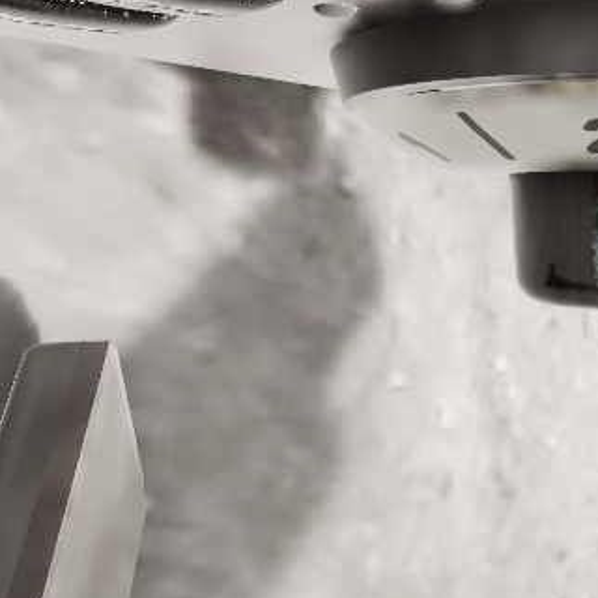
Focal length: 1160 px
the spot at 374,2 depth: 7.4 cm.
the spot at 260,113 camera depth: 13.2 cm.
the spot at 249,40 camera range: 9.1 cm.
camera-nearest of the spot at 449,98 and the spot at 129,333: The spot at 449,98.
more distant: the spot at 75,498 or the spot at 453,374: The spot at 453,374.
